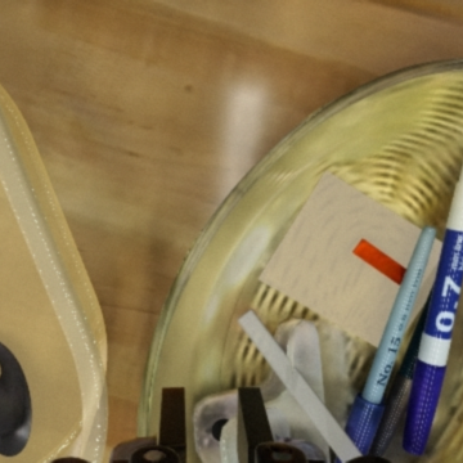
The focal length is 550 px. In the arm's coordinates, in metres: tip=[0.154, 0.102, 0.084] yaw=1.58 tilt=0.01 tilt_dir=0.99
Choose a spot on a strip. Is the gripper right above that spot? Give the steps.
Strip: pixel (320, 410)
Spot straight below the gripper: (203, 335)
Offset right in the picture ≈ 0.051 m
Offset up in the picture ≈ -0.027 m
Picture right, in the arm's axes = (cos(yaw), sin(yaw)) = (cos(1.58), sin(1.58)) = (-0.009, 1.000)
Picture up, in the arm's axes = (-sin(yaw), cos(yaw)) = (-1.000, -0.009)
Move = offset right * picture right + offset up * picture up = 0.051 * (-0.009, 1.000) + (-0.027) * (-1.000, -0.009) = (0.027, 0.051) m
Target = tip + move = (0.154, 0.102) + (0.027, 0.051) = (0.181, 0.153) m
Distance to move = sqrt(0.027^2 + 0.051^2) = 0.058 m
Lined up (within 0.02 m)? 0.058 >= 0.02, so no
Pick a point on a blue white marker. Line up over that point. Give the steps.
Blue white marker: pixel (441, 305)
Spot straight below the gripper: (203, 335)
Offset right in the picture ≈ 0.104 m
Offset up in the picture ≈ 0.017 m
Picture right, in the arm's axes = (cos(yaw), sin(yaw)) = (cos(1.58), sin(1.58)) = (-0.009, 1.000)
Picture up, in the arm's axes = (-sin(yaw), cos(yaw)) = (-1.000, -0.009)
Move = offset right * picture right + offset up * picture up = 0.104 * (-0.009, 1.000) + 0.017 * (-1.000, -0.009) = (-0.018, 0.104) m
Target = tip + move = (0.154, 0.102) + (-0.018, 0.104) = (0.136, 0.206) m
Distance to move = sqrt((-0.018)^2 + 0.104^2) = 0.106 m
Lined up before moving (within 0.02 m)? 0.106 >= 0.02, so no
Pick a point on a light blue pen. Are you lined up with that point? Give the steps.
Light blue pen: pixel (355, 426)
Spot straight below the gripper: (203, 335)
Offset right in the picture ≈ 0.071 m
Offset up in the picture ≈ -0.042 m
Picture right, in the arm's axes = (cos(yaw), sin(yaw)) = (cos(1.58), sin(1.58)) = (-0.009, 1.000)
Picture up, in the arm's axes = (-sin(yaw), cos(yaw)) = (-1.000, -0.009)
Move = offset right * picture right + offset up * picture up = 0.071 * (-0.009, 1.000) + (-0.042) * (-1.000, -0.009) = (0.041, 0.071) m
Target = tip + move = (0.154, 0.102) + (0.041, 0.071) = (0.195, 0.173) m
Distance to move = sqrt(0.041^2 + 0.071^2) = 0.082 m
Lined up (within 0.02 m)? 0.082 >= 0.02, so no
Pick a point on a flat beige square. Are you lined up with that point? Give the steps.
Flat beige square: pixel (337, 260)
Spot straight below the gripper: (203, 335)
Offset right in the picture ≈ 0.061 m
Offset up in the picture ≈ 0.034 m
Picture right, in the arm's axes = (cos(yaw), sin(yaw)) = (cos(1.58), sin(1.58)) = (-0.009, 1.000)
Picture up, in the arm's axes = (-sin(yaw), cos(yaw)) = (-1.000, -0.009)
Move = offset right * picture right + offset up * picture up = 0.061 * (-0.009, 1.000) + 0.034 * (-1.000, -0.009) = (-0.035, 0.061) m
Target = tip + move = (0.154, 0.102) + (-0.035, 0.061) = (0.119, 0.163) m
Distance to move = sqrt((-0.035)^2 + 0.061^2) = 0.070 m
Lined up (within 0.02 m)? 0.070 >= 0.02, so no
